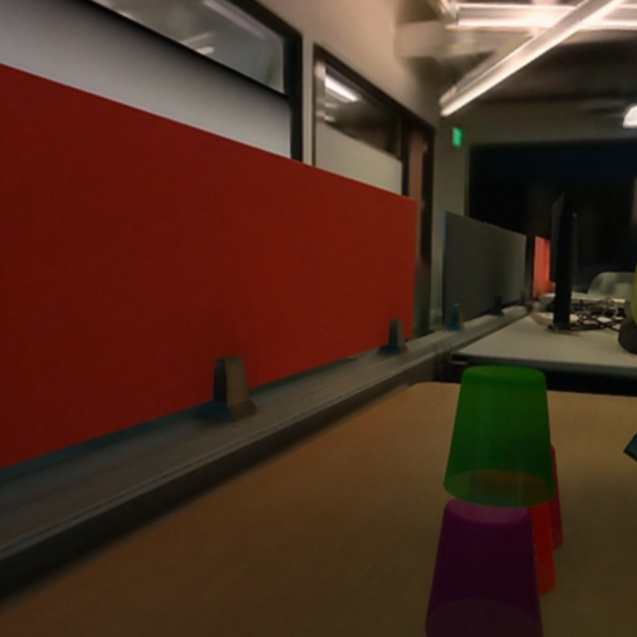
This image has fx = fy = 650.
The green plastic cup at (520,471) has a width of 6.5 cm.
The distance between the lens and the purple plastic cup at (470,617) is 39.2 cm.
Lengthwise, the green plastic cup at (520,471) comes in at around 10.0 cm.
